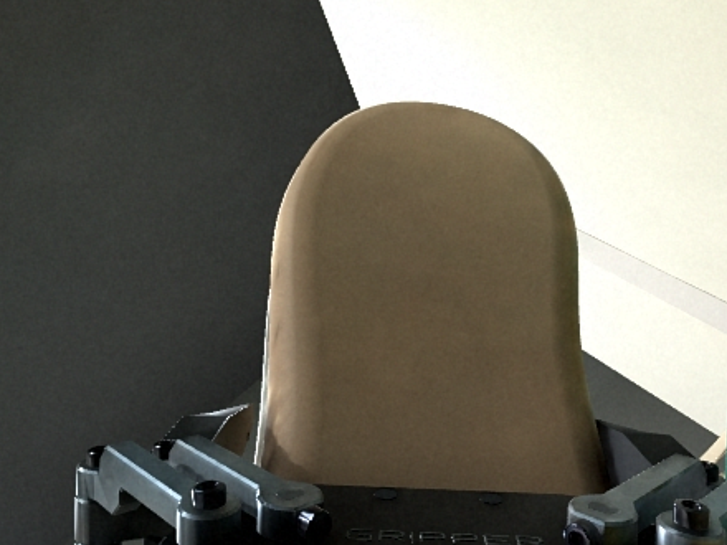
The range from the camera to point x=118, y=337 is 206 cm.
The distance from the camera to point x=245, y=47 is 187 cm.
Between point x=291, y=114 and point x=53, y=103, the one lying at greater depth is point x=291, y=114.
